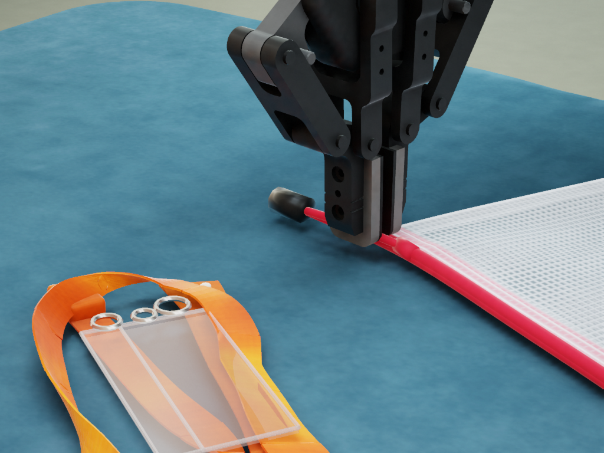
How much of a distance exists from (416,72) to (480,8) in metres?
0.047

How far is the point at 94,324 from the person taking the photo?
21.59 inches

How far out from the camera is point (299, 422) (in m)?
0.504

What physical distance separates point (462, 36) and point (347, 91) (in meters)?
0.061

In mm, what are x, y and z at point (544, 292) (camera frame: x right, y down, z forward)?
(89, 24, 579)

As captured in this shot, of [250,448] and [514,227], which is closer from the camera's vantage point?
[250,448]

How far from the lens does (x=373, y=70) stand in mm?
573

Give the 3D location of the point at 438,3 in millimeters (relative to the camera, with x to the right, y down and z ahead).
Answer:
(51, -83, 586)

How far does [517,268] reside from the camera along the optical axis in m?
0.598

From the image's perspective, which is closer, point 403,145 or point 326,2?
point 326,2

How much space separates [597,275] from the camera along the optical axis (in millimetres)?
592

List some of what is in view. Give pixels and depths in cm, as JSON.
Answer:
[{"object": "clear card holder", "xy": [168, 372], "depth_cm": 52.1}]

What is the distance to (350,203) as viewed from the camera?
0.603m

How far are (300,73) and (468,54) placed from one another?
9.8 cm

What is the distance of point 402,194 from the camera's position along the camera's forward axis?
2.028 feet

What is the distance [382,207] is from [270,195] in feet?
0.182

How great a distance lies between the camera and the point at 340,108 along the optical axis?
60.4 centimetres

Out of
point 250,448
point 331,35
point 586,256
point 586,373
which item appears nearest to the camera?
point 250,448
